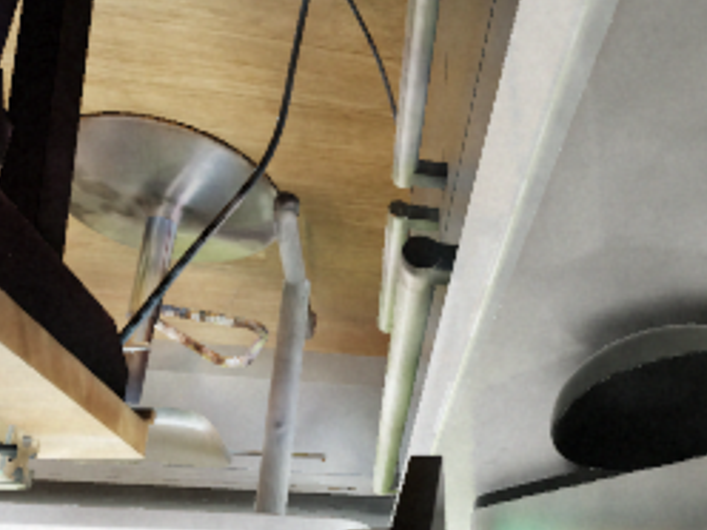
Give the depth of point (423, 517) relative to the camera. (Unit: cm) Round it. Roughly 12 centimeters.
How much farther away does point (112, 192) sit than point (89, 314)? (Unit: cm) Round it. Roughly 108 centimeters.
If you measured from the camera, would point (503, 508) or point (84, 454) be closer? Point (503, 508).
how far is point (423, 517) from point (503, 508) in real life
(Unit: cm) Round it. Roughly 15 centimeters.
Give an estimate of the distance between point (84, 454) and point (89, 314). (Unit: cm) Round it. Roughly 13 centimeters.
Which lies at the greater depth: point (297, 497) or point (27, 445)? Point (297, 497).
